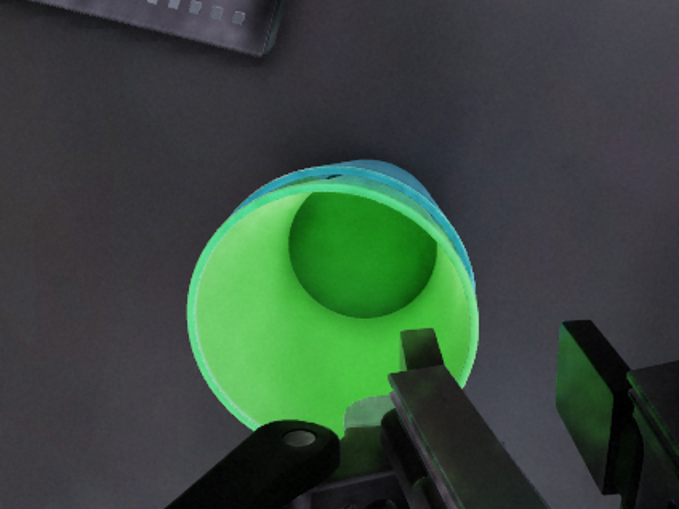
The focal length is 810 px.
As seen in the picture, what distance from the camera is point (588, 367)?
0.488ft

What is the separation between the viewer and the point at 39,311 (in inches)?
13.59

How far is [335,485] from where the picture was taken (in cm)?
11.8

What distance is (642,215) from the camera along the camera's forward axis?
11.69 inches

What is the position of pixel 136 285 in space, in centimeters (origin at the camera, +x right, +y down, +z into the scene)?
(-8.5, 1.4, 33.4)

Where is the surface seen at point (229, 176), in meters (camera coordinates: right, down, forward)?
(-0.043, -0.030, 0.315)

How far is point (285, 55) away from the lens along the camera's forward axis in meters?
0.30

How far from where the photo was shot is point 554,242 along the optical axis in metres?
0.30

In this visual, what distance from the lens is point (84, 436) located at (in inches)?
14.18

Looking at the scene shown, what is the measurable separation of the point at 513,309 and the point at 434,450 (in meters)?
0.22

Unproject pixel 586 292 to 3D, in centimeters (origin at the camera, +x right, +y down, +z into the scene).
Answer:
(9.7, 1.6, 30.8)

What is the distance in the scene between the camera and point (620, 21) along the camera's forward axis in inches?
10.95

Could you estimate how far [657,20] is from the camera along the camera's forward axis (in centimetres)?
27.6
